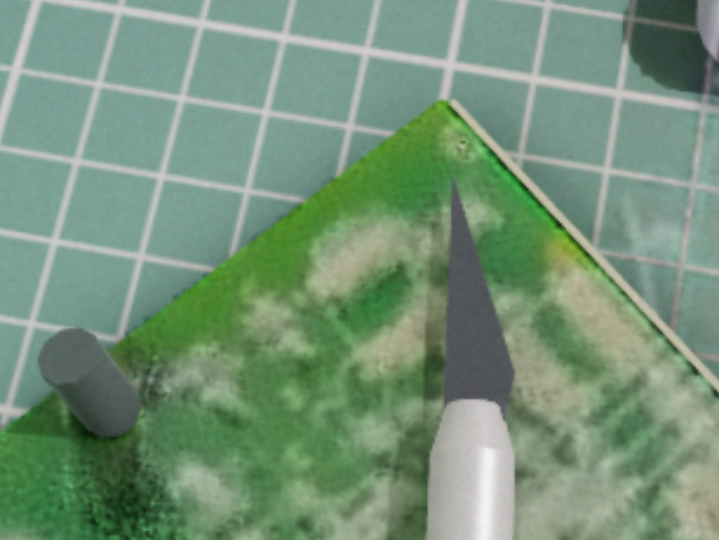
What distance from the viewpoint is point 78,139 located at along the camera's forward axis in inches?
6.51

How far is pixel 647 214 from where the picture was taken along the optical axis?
0.159 metres

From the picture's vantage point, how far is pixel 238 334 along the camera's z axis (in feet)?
0.469

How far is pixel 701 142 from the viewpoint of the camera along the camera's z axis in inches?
6.38

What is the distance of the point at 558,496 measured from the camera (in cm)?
13.6

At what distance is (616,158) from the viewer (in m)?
0.162

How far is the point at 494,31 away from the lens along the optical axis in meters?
0.168

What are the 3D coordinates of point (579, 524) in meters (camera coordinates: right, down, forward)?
(0.021, 0.024, 0.135)

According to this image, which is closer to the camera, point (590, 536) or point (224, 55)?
point (590, 536)

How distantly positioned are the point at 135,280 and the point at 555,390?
0.162 ft

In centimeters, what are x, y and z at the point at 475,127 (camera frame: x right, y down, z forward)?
(1.2, -1.5, 15.0)

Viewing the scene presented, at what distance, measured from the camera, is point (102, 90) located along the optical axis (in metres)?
0.167

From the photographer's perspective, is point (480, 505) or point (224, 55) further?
point (224, 55)

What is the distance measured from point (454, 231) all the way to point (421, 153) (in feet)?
0.036

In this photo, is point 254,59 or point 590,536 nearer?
point 590,536

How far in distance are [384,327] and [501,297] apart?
12mm

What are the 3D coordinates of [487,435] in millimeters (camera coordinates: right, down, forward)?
(12, 15, 131)

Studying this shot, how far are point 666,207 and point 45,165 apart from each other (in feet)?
0.230

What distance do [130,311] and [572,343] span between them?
0.049 metres

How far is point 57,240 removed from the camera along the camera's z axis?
0.161m
